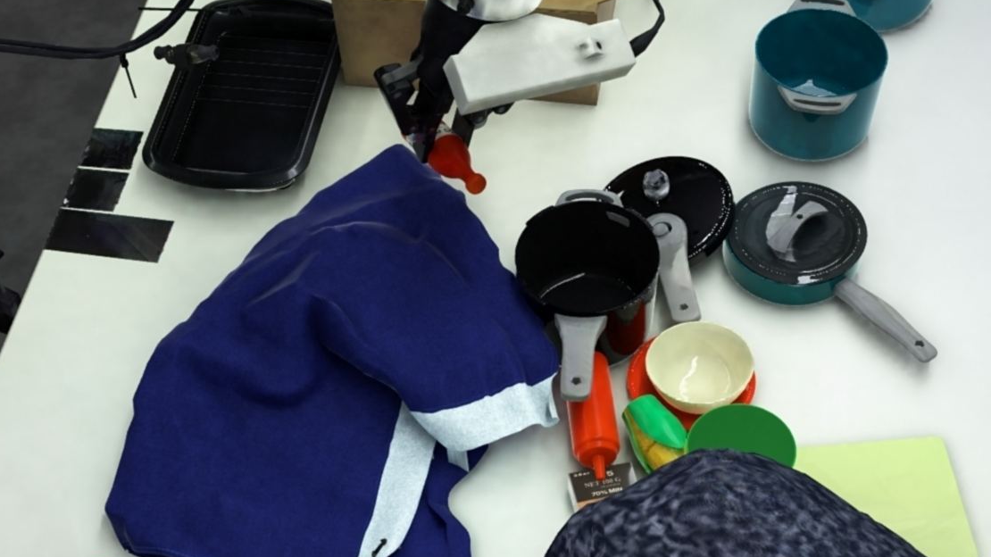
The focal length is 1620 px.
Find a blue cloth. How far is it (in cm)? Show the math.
Location: (363, 311)
Opposite edges: (193, 311), (481, 457)
Apparent span = √((481 - 193)² + (457 - 311)²) = 323 px
True span ≈ 25.6 cm
Depth = focal length · true span / apparent span = 1620 · 25.6 / 323 = 128.4 cm
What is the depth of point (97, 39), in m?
2.740
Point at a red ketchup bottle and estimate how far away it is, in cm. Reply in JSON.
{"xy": [449, 144], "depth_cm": 126.6}
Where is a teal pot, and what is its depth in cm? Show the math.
Location: (790, 114)
Opposite edges: (753, 61), (879, 93)
Apparent span = √((879 - 753)² + (93 - 61)²) = 130 px
True span ≈ 10.8 cm
Depth = focal length · true span / apparent span = 1620 · 10.8 / 130 = 134.6 cm
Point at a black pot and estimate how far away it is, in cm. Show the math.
Location: (583, 271)
Opposite edges: (560, 195), (625, 358)
Apparent span = √((625 - 560)² + (358 - 195)²) = 175 px
True span ≈ 14.2 cm
Depth = focal length · true span / apparent span = 1620 · 14.2 / 175 = 131.5 cm
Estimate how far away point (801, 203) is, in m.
1.340
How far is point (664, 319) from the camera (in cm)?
131.7
